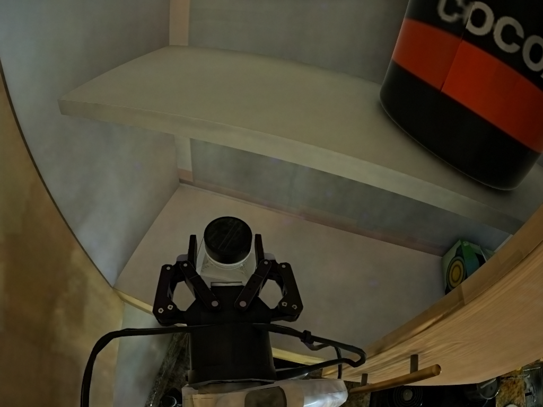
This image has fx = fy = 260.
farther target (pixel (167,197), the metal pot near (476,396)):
The metal pot near (476,396)
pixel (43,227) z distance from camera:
19.6cm
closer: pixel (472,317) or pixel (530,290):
Pixel (530,290)
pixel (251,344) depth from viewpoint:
18.0cm
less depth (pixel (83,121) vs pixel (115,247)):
Pixel (83,121)
